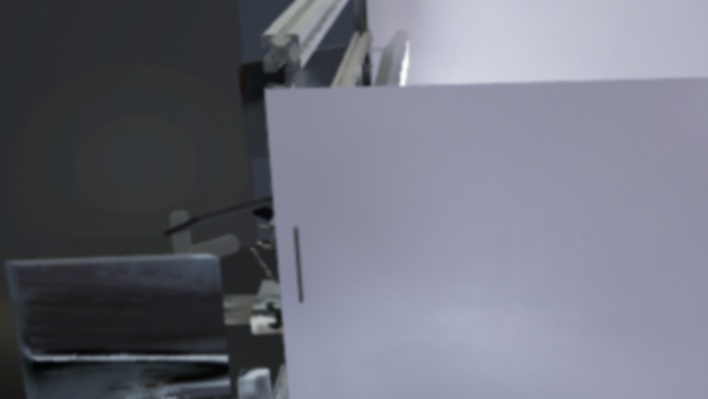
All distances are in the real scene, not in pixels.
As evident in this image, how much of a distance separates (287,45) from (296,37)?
14 mm

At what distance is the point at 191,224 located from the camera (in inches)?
101.21

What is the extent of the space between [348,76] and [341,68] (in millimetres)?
74

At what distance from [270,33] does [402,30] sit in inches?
47.90

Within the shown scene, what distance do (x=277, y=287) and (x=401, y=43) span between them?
1002 millimetres

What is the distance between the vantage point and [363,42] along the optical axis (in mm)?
2305

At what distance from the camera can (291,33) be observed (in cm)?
119.4

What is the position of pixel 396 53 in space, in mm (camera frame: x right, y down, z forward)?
(80, -276, 2132)

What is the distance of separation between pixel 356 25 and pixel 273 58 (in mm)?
1233

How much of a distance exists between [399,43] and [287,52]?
3.475ft

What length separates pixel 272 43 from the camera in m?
1.20

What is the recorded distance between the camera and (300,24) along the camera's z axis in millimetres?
1255

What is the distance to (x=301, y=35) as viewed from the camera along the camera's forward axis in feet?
3.98

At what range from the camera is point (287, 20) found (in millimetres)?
1285

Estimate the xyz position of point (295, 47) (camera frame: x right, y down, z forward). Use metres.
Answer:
(-0.064, -0.168, 1.246)

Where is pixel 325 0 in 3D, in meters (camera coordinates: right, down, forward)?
(-0.036, -0.251, 1.430)

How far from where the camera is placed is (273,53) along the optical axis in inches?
47.30

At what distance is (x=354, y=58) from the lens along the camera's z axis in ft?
7.04
